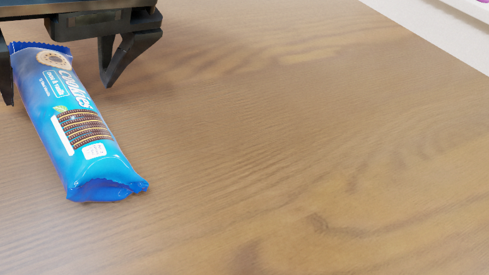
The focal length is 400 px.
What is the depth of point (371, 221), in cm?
30.6
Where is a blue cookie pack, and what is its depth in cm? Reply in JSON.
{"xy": [75, 123], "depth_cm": 27.0}
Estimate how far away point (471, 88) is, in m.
0.52
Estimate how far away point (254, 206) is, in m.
0.30
